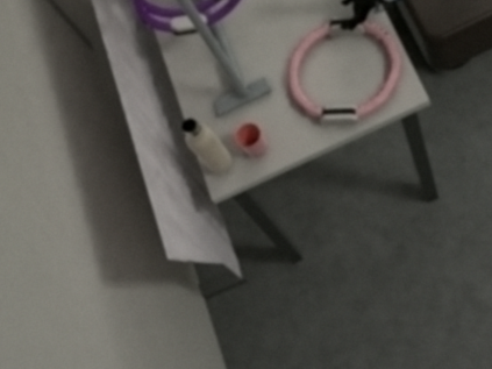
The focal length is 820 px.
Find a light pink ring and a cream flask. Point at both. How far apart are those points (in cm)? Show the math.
Light pink ring: pixel (351, 113), depth ~ 196.9 cm
Cream flask: pixel (193, 132), depth ~ 186.7 cm
Difference across the image ~ 37.5 cm
Depth difference = 196.9 - 186.7 = 10.2 cm
Distance = sqrt(difference across the image**2 + depth difference**2) = sqrt(37.5**2 + 10.2**2) = 38.9 cm
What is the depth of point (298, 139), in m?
2.030
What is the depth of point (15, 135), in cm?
178.3
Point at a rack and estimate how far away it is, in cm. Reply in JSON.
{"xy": [222, 47], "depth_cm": 213.3}
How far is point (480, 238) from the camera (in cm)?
254.9
